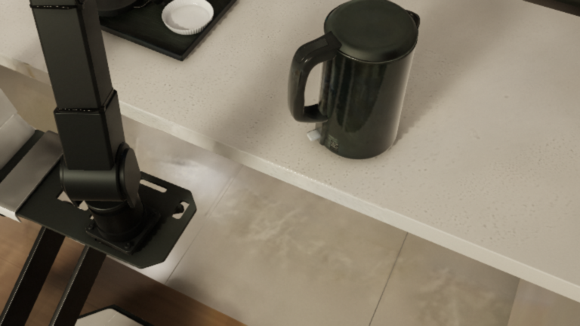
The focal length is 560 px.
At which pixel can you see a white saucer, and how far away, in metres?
(176,13), 1.132 metres

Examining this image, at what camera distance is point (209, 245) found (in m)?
1.793

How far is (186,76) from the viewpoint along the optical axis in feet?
3.422

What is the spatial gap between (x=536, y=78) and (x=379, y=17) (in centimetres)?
41.6

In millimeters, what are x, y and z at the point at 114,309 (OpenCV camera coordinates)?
(-446, 373, 1433)

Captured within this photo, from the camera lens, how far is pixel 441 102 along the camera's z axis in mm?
1008

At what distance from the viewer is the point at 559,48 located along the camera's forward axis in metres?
1.089

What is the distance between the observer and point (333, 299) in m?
1.690

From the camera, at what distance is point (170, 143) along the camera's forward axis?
6.656 ft

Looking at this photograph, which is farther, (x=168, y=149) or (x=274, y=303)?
(x=168, y=149)

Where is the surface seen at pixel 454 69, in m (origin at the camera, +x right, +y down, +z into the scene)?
(0.308, -0.176, 1.057)

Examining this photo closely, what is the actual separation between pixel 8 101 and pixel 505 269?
0.810 metres

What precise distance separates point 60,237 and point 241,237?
33.47 inches

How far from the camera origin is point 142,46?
108.9 centimetres

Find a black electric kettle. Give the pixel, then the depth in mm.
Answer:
[354,115], 847 mm

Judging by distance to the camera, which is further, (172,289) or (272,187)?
(272,187)

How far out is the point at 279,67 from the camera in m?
1.057

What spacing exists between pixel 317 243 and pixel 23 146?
1.064 m

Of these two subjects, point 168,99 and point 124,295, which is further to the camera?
point 124,295
